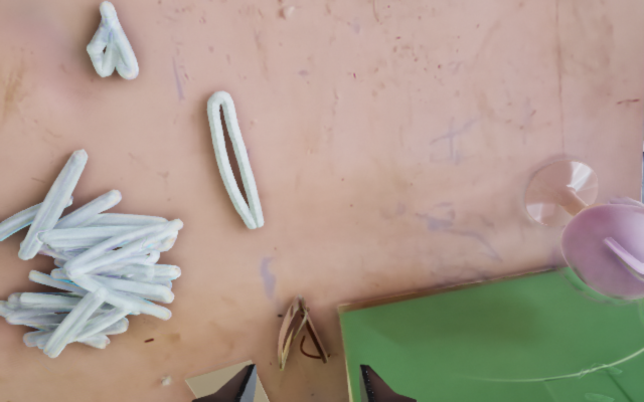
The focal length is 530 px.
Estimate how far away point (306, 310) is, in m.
0.382
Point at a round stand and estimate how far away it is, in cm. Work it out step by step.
Pixel: (543, 200)
Endpoints: (526, 211), (595, 174)
Span in pixels = √((595 − 526)² + (211 − 174)²) = 78 px
True span ≈ 5.0 cm
Depth = focal length × true span ÷ span in pixels = 530 × 5.0 ÷ 78 = 34.0 cm
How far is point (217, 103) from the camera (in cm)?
31.8
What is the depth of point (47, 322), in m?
0.374
